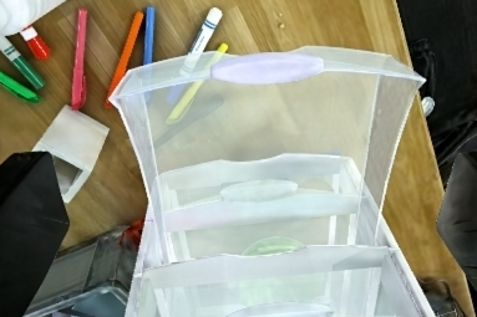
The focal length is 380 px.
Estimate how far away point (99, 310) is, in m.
0.734
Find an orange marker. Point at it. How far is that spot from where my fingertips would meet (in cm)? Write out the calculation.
Where the fingertips would meet: pixel (247, 158), depth ≈ 9.5 cm
Orange marker: pixel (132, 31), depth ≈ 45.7 cm
Forward = object depth - fingertip depth = 45.7 - 9.5 = 36.2 cm
Right of the fingertips ≈ -12.9 cm
Down from the fingertips ≈ -13.0 cm
Distance = sqrt(forward^2 + right^2 + down^2) = sqrt(36.2^2 + (-12.9)^2 + (-13.0)^2) = 40.6 cm
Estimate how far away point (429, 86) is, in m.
1.220
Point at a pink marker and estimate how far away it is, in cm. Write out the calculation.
Location: (80, 30)
Opposite edges: (78, 68), (82, 9)
Apparent size = sqrt((82 - 78)^2 + (68 - 9)^2) = 59 px
Physical size ≈ 7.4 cm
Depth = focal length * physical size / apparent size = 380 * 7.4 / 59 = 47.7 cm
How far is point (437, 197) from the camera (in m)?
0.636
